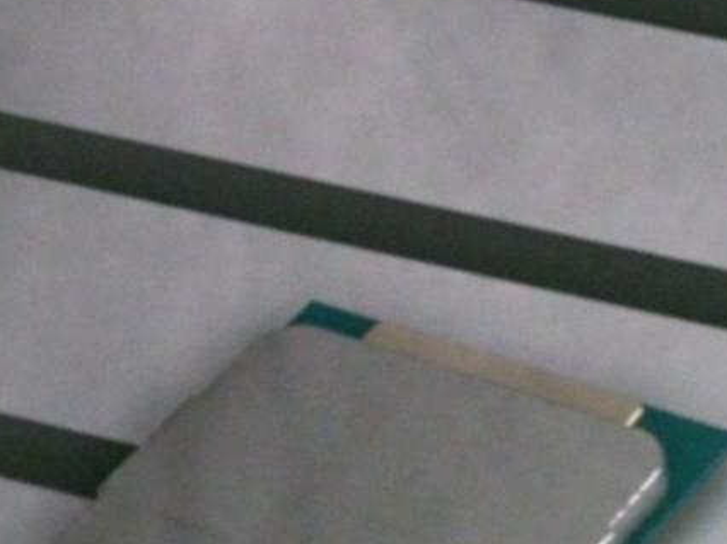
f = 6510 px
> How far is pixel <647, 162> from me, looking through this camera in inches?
23.8 inches
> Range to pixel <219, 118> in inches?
24.3 inches
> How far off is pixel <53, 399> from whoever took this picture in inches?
23.1 inches
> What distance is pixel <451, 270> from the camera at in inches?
23.4 inches
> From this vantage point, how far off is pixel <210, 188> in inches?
24.2 inches
